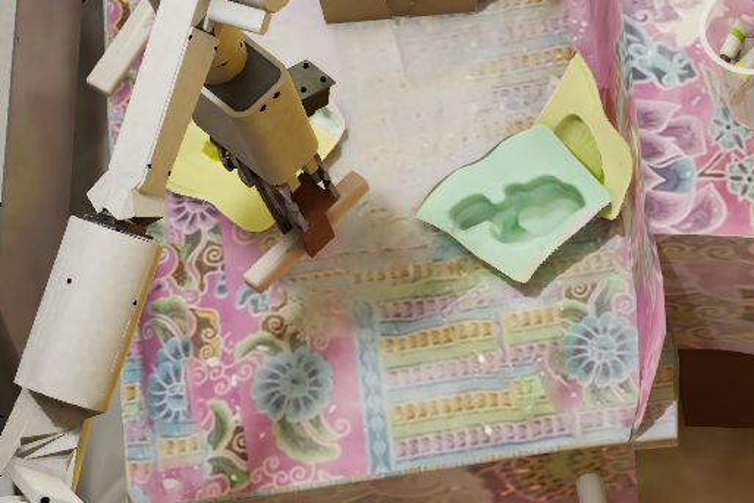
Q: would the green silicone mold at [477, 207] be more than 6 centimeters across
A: yes
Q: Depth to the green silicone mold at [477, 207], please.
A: 224 centimeters
